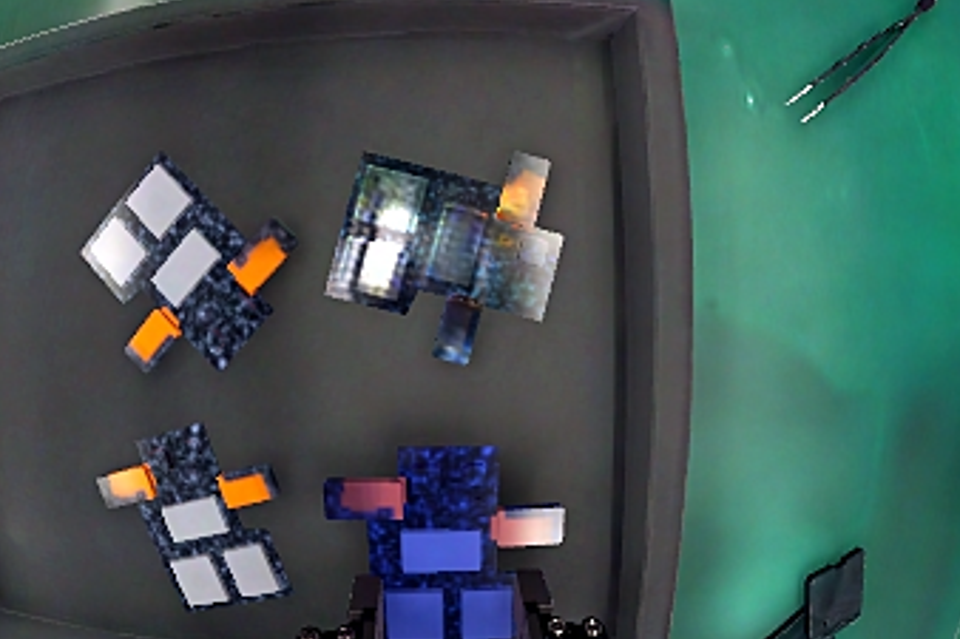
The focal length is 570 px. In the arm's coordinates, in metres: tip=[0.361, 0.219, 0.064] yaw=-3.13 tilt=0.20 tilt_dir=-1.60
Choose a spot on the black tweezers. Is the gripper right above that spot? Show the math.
Black tweezers: at (924, 4)
Spot straight below the gripper: (446, 558)
Offset right in the image ≈ 0.239 m
Offset up in the image ≈ 0.241 m
Image right, in the arm's axes = (cos(yaw), sin(yaw)) = (cos(-3.13), sin(-3.13)) = (-1.000, -0.012)
Image up, in the arm's axes = (-sin(yaw), cos(yaw)) = (0.012, -1.000)
Move = offset right · image right + offset up · image up = 0.239 · (-1.000, -0.012) + 0.241 · (0.012, -1.000) = (-0.236, -0.244) m
Target = tip + move = (0.361, 0.219) + (-0.236, -0.244) = (0.125, -0.025) m
Length of the move = √((-0.236)² + (-0.244)²) = 0.339 m
Lined up (within 0.02 m)? 0.339 ≥ 0.02, so no
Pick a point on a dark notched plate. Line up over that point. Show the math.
Dark notched plate: at (833, 600)
Spot straight below the gripper: (446, 558)
Offset right in the image ≈ 0.177 m
Offset up in the image ≈ -0.047 m
Image right, in the arm's axes = (cos(yaw), sin(yaw)) = (cos(-3.13), sin(-3.13)) = (-1.000, -0.012)
Image up, in the arm's axes = (-sin(yaw), cos(yaw)) = (0.012, -1.000)
Move = offset right · image right + offset up · image up = 0.177 · (-1.000, -0.012) + (-0.047) · (0.012, -1.000) = (-0.178, 0.045) m
Target = tip + move = (0.361, 0.219) + (-0.178, 0.045) = (0.183, 0.264) m
Length of the move = √((-0.178)² + 0.045²) = 0.184 m
Already lined up (within 0.02 m)? 0.184 ≥ 0.02, so no
